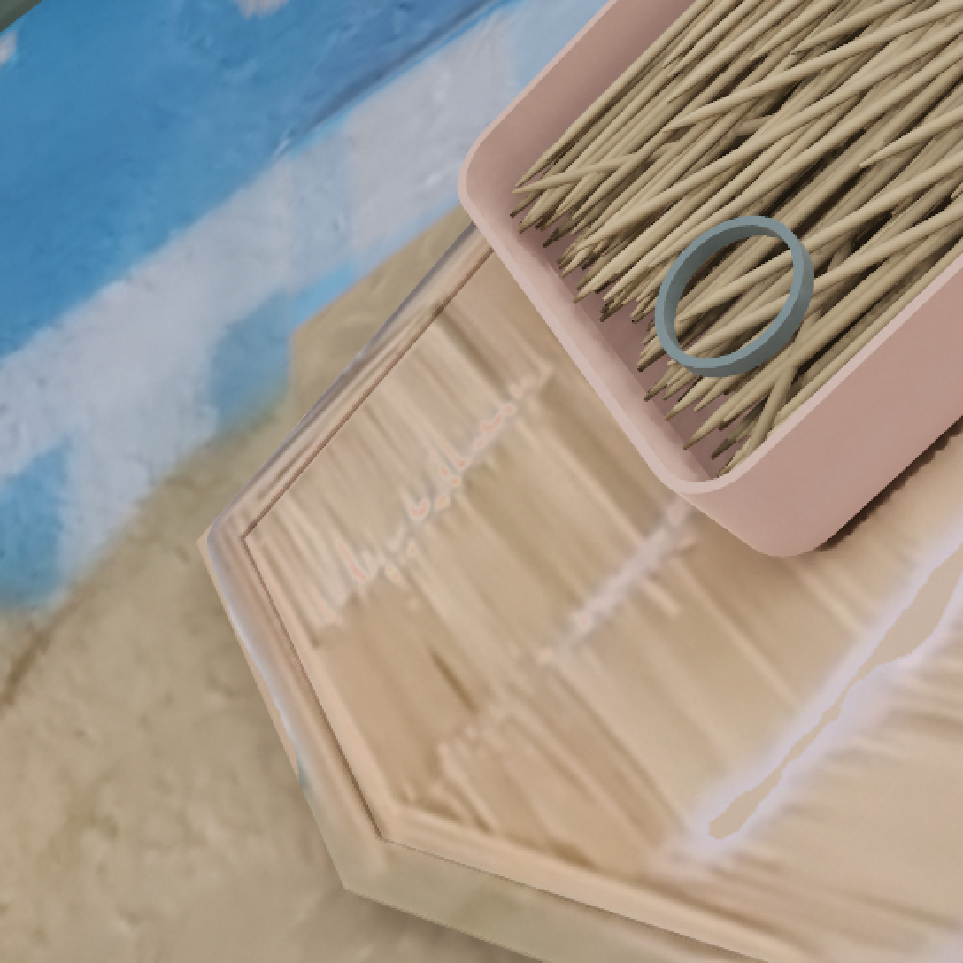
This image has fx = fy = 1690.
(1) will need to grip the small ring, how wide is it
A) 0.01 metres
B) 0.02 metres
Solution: B) 0.02 metres
